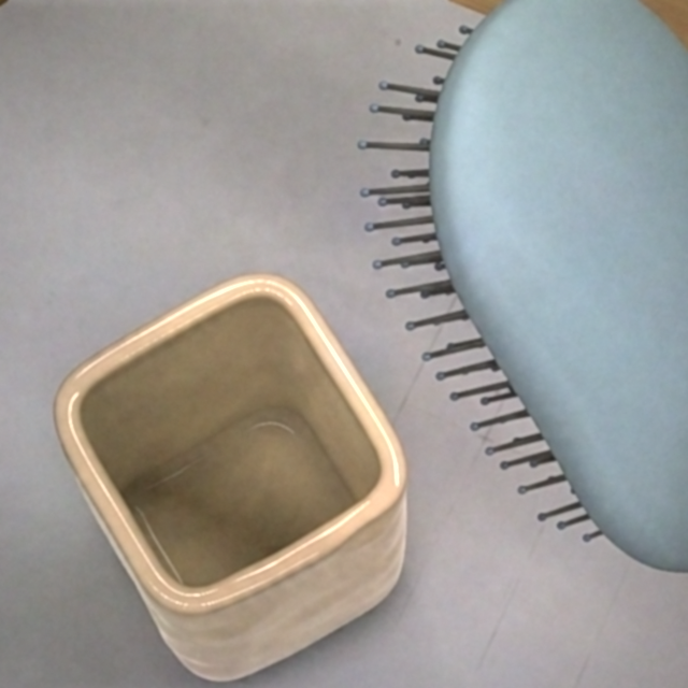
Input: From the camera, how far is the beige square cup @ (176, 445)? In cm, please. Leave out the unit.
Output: 57.4
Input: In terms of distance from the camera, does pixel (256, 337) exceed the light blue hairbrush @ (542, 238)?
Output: Yep
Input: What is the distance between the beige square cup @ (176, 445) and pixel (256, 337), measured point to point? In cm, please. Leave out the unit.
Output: 6.2
